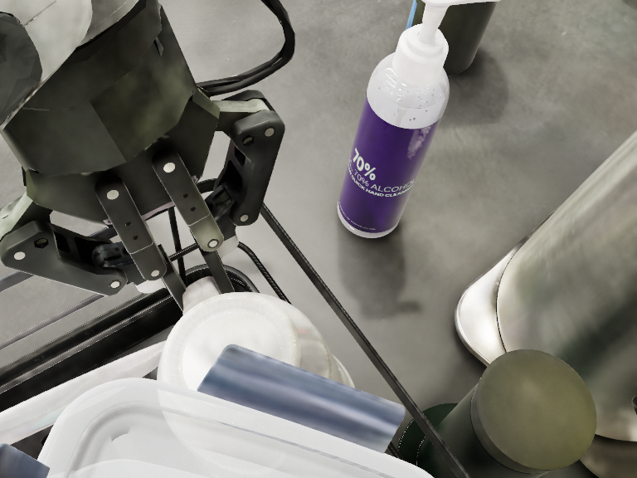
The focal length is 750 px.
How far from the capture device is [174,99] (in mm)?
279

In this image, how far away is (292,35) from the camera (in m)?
0.402

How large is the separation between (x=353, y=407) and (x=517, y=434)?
98 mm

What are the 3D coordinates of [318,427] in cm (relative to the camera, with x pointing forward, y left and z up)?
(29.8, 0.0, -7.5)

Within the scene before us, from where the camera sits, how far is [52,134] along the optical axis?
0.262 meters

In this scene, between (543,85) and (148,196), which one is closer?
(148,196)

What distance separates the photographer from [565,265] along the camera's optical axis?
1.362ft

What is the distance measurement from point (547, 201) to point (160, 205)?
0.349 meters

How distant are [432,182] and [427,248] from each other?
0.192 feet

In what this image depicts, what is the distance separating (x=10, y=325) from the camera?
0.482 metres

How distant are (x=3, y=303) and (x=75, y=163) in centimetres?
25.5

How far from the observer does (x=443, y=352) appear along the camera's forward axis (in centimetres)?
50.7

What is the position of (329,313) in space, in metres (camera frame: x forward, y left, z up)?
(0.511, -0.008, -0.051)

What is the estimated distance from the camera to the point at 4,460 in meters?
0.230

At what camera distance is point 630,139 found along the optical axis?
1.257 ft

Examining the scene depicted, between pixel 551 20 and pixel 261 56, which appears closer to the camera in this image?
pixel 261 56
